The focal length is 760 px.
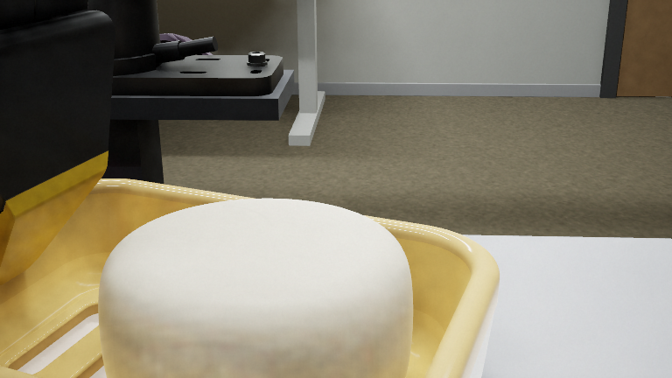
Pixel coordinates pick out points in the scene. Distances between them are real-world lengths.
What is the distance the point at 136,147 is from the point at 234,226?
29.5 cm

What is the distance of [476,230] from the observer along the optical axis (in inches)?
71.77

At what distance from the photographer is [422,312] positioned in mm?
192

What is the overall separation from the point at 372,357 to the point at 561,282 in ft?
0.388

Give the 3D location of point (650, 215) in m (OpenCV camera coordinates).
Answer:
(0.784, 0.067, 1.905)

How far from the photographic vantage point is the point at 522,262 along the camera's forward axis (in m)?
0.256

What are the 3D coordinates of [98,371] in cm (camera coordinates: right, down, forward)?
(-5.8, 4.4, 18.6)

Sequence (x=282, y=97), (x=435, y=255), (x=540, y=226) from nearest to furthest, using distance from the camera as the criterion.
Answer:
(x=435, y=255)
(x=282, y=97)
(x=540, y=226)

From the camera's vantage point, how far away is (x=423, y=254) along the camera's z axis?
192mm

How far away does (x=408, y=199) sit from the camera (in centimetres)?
202.6

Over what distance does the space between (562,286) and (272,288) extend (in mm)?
131

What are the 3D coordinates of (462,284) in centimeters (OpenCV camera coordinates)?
(3.0, 2.3, 18.0)

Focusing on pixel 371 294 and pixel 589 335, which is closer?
pixel 371 294

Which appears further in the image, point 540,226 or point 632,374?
point 540,226

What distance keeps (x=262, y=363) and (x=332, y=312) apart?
15 mm

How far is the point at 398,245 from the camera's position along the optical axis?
163mm

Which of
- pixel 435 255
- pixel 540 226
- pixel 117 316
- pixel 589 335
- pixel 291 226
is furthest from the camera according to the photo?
pixel 540 226

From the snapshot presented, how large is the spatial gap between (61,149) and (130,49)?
256 mm

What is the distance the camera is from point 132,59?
0.418 m

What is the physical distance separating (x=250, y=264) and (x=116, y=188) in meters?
0.091

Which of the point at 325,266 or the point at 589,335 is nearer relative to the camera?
the point at 325,266

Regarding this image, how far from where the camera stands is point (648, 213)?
192.1 centimetres

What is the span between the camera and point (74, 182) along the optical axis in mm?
183
